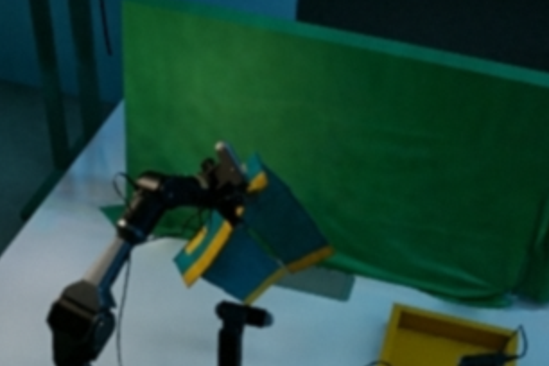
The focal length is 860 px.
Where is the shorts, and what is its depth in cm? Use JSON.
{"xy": [250, 278], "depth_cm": 190.2}
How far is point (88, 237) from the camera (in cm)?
217.2
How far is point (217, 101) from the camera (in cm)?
193.1
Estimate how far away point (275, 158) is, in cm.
200.6
